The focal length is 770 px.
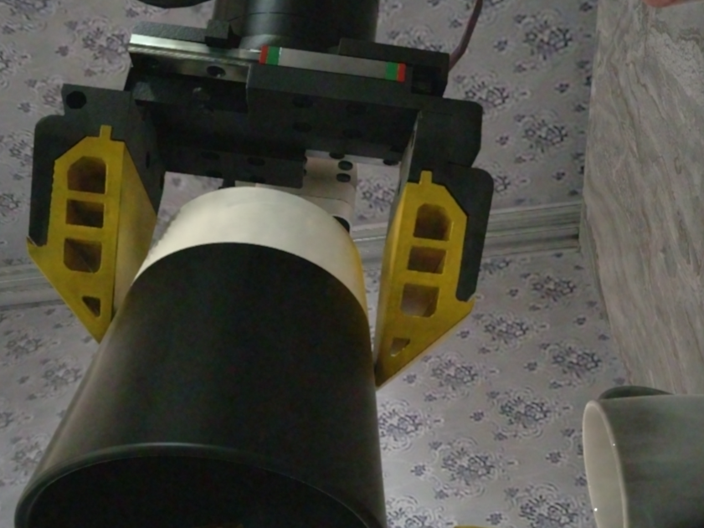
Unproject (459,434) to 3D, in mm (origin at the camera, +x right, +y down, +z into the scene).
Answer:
(107, 170, 758)

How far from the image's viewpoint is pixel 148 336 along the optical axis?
0.181 m

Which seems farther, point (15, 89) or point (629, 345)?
point (15, 89)

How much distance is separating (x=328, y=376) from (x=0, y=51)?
76.4cm

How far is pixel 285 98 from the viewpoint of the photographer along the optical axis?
227 mm

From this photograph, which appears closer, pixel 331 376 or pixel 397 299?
pixel 331 376

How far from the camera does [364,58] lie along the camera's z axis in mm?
232

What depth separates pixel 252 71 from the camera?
0.740 ft

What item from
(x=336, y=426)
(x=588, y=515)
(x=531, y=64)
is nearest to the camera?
(x=336, y=426)

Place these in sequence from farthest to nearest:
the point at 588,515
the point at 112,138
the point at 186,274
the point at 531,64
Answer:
the point at 531,64 → the point at 588,515 → the point at 112,138 → the point at 186,274

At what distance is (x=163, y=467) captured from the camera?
0.231m

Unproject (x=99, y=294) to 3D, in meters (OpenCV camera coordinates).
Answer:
(-0.073, 0.009, 0.221)

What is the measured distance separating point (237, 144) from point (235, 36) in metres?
0.041

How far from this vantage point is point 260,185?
0.314 metres

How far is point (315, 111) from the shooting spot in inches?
9.14

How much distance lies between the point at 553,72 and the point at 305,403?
2.411 ft

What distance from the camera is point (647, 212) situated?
2.017ft

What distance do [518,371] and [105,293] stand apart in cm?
64.5

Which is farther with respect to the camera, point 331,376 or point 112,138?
point 112,138

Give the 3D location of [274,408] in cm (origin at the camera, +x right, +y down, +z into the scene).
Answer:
(-1.7, 3.1, 16.4)

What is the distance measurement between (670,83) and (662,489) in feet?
1.000

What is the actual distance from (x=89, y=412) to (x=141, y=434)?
20 millimetres

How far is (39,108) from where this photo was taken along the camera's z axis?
0.850m
